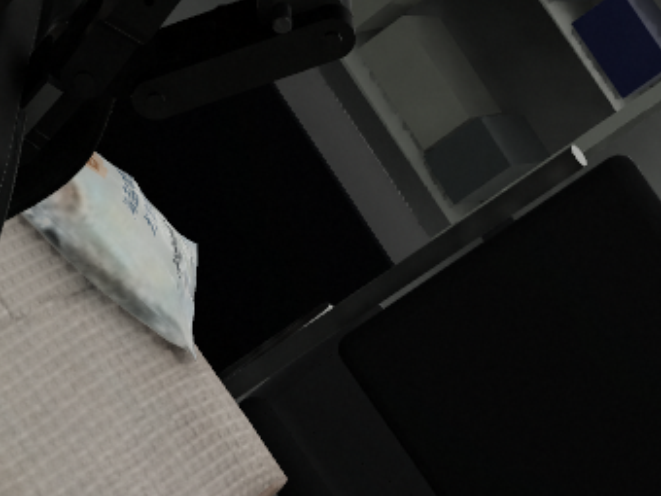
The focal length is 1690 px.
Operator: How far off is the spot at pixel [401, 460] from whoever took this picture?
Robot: 171.6 centimeters
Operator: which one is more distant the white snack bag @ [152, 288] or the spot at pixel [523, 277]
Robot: The spot at pixel [523, 277]
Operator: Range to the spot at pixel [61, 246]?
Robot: 88.9 centimeters
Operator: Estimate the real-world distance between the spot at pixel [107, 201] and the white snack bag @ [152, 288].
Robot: 5.4 centimeters
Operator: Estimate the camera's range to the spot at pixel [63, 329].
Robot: 85.5 centimeters
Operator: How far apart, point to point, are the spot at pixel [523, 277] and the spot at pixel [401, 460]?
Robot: 38.9 centimeters
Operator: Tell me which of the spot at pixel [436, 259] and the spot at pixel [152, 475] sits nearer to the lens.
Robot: The spot at pixel [152, 475]
